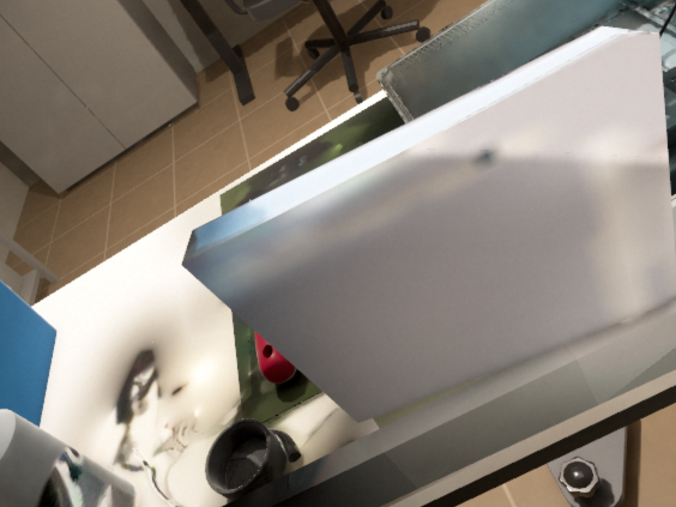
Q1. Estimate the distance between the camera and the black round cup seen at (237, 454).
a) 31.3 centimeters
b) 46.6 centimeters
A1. b

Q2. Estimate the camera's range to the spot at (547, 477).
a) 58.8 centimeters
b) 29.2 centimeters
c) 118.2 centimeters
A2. c

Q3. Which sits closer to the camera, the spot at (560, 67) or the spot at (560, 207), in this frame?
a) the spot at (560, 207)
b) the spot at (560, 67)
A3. b

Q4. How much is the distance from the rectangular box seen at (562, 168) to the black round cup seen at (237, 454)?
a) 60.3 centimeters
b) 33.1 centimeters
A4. b

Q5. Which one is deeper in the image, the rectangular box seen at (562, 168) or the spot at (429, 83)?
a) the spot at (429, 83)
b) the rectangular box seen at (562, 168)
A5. a

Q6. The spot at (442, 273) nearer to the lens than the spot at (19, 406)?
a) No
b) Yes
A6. b

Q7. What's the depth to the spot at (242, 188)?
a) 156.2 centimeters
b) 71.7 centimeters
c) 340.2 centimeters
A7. b

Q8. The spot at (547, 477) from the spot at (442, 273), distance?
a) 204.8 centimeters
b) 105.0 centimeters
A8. b

